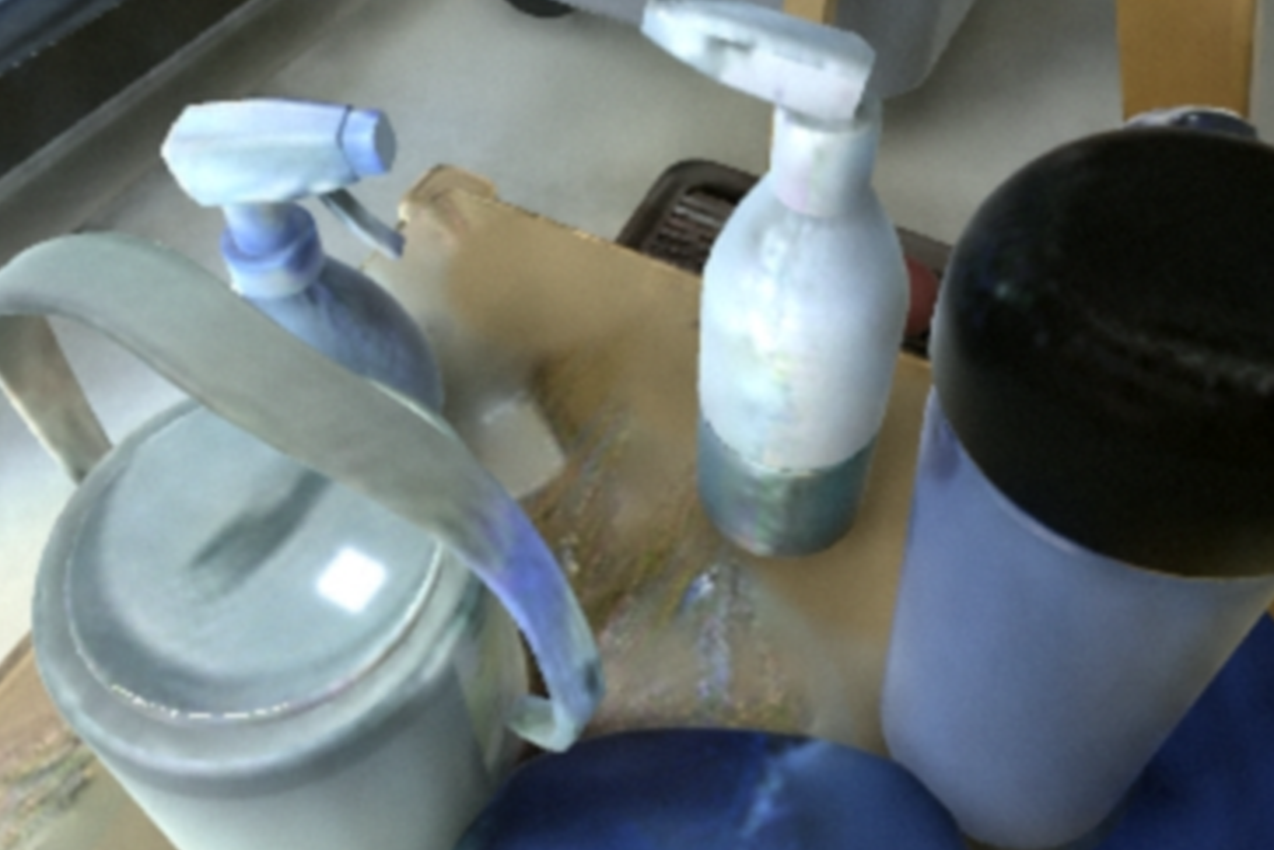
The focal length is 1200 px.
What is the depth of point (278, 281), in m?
0.40
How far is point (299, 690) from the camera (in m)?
0.30
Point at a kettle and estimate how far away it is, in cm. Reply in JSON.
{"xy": [260, 515], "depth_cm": 33.2}
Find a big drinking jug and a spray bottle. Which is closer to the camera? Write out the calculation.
Big drinking jug: pixel (1181, 278), depth ≈ 23.5 cm
Spray bottle: pixel (820, 306), depth ≈ 35.4 cm
Compare the depths: 23.5 < 35.4
Closer: big drinking jug
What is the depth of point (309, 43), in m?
1.27
